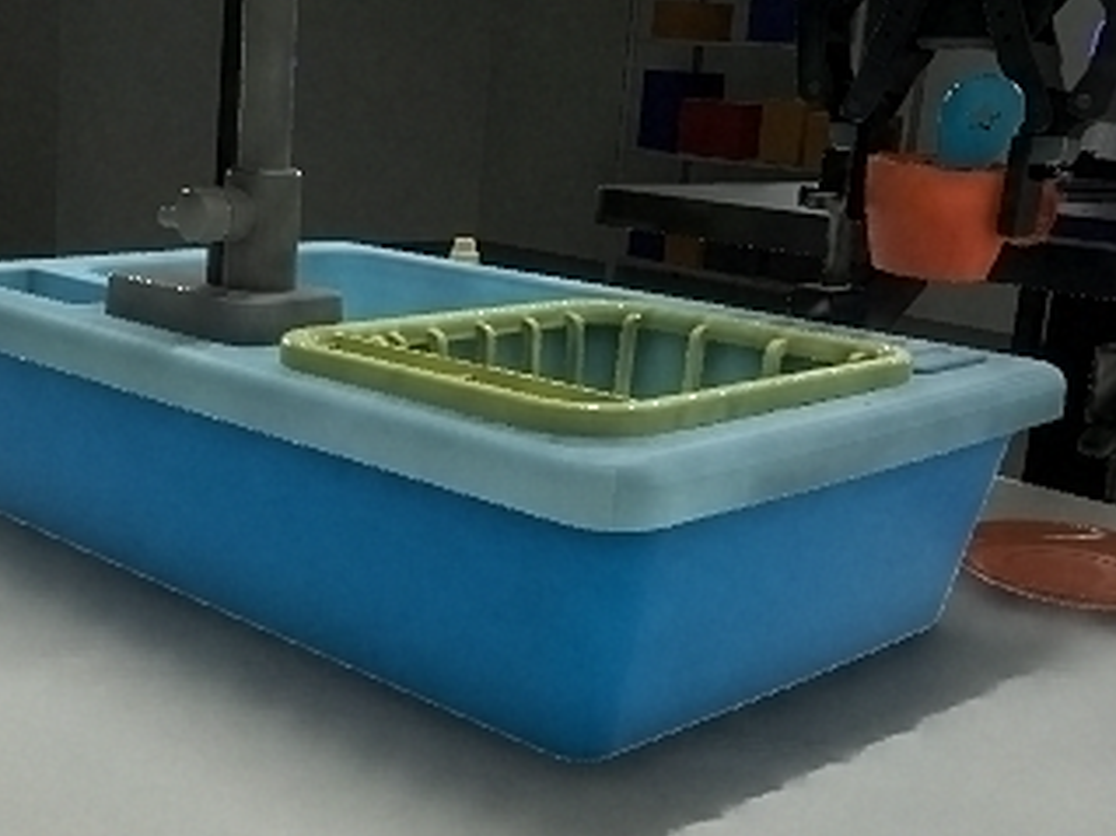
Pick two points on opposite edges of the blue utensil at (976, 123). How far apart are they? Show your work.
True size ≈ 2.7 cm
Edges: (941, 113), (1013, 134)
Size in pixels = sqrt((1013 - 941)^2 + (134 - 113)^2) = 75 px
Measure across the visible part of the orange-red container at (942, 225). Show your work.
True size ≈ 4.3 cm
Edges: (960, 168), (960, 279)
Size in pixels = 279 - 168 = 111 px
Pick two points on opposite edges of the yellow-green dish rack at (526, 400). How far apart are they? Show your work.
True size ≈ 19.8 cm
Edges: (291, 369), (913, 369)
Size in pixels = 913 - 291 = 622 px
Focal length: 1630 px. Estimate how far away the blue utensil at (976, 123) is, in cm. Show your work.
Distance from the camera = focal length * true size / size in pixels = 1630 * 2.7 / 75 = 58.7 cm
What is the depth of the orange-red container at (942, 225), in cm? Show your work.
Distance from the camera = focal length * true size / size in pixels = 1630 * 4.3 / 111 = 63.1 cm
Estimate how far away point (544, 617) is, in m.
0.450
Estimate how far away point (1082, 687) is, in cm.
54.7
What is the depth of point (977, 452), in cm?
55.7
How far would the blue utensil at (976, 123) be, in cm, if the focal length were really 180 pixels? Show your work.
Distance from the camera = focal length * true size / size in pixels = 180 * 2.7 / 75 = 6.5 cm
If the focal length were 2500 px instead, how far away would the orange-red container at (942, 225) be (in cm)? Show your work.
Distance from the camera = focal length * true size / size in pixels = 2500 * 4.3 / 111 = 96.8 cm
